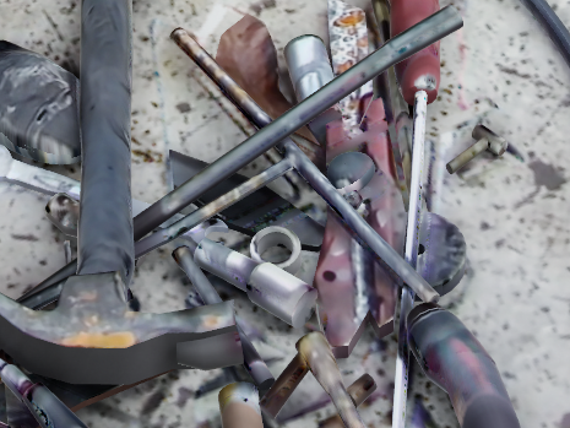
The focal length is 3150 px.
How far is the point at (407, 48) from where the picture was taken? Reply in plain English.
The camera is 1.4 m from the point at (407, 48).
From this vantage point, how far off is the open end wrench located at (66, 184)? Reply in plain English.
1.4 m, roughly.
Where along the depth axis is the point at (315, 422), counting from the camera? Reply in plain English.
Estimated at 1.3 m.
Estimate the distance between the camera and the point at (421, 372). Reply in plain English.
Looks like 1.3 m.
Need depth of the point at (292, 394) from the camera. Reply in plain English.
Approximately 1.3 m.
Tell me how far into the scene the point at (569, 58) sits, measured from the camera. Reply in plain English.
The depth is 1.4 m.
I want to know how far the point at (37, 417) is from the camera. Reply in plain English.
Its depth is about 1.3 m.
